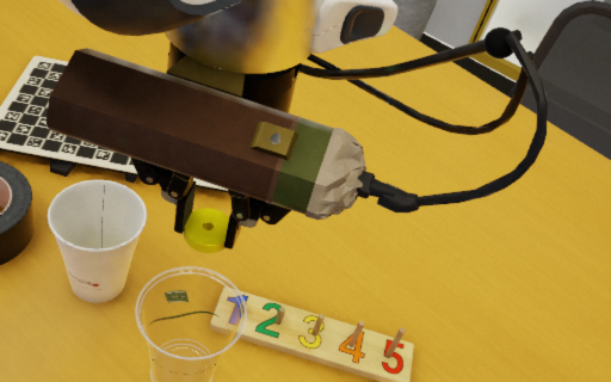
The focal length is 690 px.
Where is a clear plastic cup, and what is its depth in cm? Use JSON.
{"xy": [184, 331], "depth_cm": 67.4}
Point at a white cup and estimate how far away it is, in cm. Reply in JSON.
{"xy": [111, 225], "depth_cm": 70.6}
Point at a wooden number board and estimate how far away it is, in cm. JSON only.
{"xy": [318, 331], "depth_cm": 71.0}
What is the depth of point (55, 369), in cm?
64.4
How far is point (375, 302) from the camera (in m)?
0.78
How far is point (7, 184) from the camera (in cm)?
72.0
